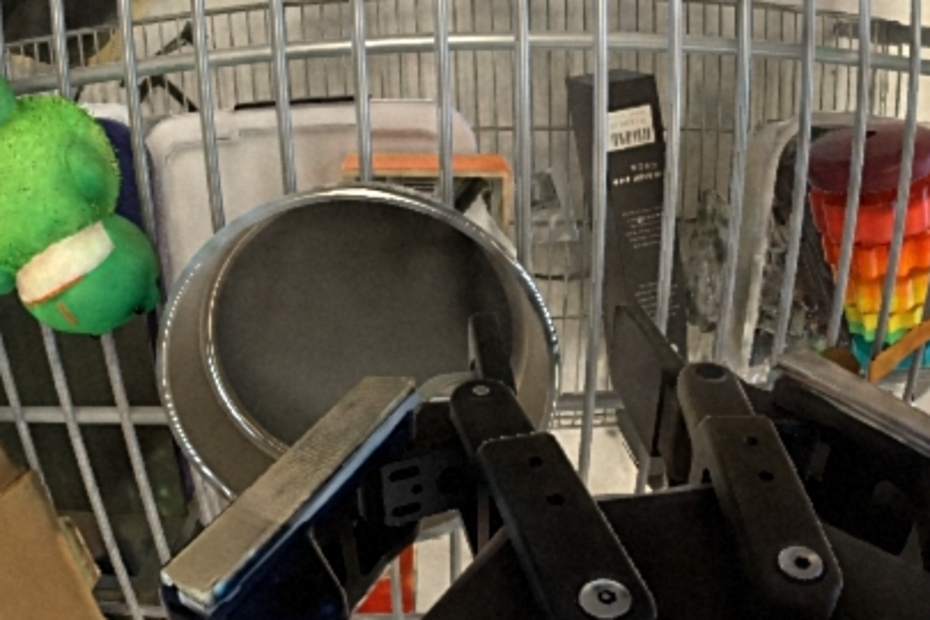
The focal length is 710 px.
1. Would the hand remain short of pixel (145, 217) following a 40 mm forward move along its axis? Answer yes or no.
no
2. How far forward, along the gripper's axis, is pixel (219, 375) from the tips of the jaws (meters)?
0.016 m
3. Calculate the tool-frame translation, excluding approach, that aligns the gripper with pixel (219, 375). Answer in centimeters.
left by 9.0 cm and down by 1.8 cm
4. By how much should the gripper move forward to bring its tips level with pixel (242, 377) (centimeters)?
1.6 cm
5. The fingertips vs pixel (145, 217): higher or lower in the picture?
lower
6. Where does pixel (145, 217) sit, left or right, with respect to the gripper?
left
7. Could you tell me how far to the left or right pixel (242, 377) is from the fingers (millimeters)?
left by 83 mm
